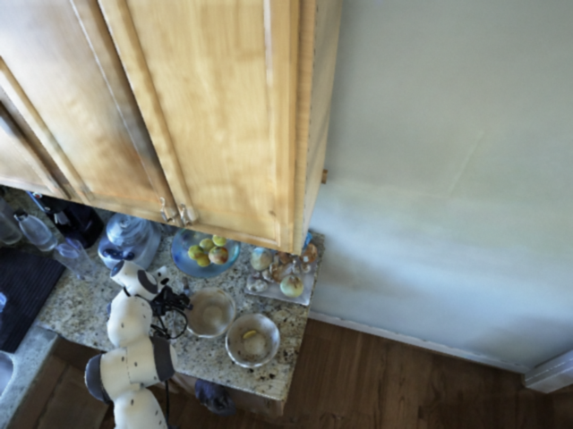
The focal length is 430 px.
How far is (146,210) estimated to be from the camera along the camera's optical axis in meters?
1.337

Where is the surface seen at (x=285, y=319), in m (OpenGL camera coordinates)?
(-0.005, -0.421, -1.718)

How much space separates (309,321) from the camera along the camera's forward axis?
2649 mm

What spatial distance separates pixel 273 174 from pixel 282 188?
0.045 metres

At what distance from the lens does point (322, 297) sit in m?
2.372

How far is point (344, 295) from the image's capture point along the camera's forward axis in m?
2.276

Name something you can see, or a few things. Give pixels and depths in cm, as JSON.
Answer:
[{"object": "clear bottle", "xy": [27, 227], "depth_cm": 170.0}, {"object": "bowl", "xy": [209, 319], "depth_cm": 171.4}, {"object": "yellow onion", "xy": [258, 257], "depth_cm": 175.6}]

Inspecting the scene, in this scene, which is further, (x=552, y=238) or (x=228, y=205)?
(x=552, y=238)

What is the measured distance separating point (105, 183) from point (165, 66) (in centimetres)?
57.4

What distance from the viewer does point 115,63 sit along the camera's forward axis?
2.751 feet

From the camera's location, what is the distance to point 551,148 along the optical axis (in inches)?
44.85

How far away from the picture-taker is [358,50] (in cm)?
104.9

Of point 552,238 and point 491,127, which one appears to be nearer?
point 491,127

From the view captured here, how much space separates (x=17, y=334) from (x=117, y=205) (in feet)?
2.578

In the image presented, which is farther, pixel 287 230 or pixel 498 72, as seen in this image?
pixel 287 230

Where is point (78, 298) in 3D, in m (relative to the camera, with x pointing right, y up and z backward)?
(-0.856, -0.348, -1.766)

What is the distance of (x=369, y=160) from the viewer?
1.363 metres

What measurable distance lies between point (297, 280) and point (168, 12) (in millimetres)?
1183
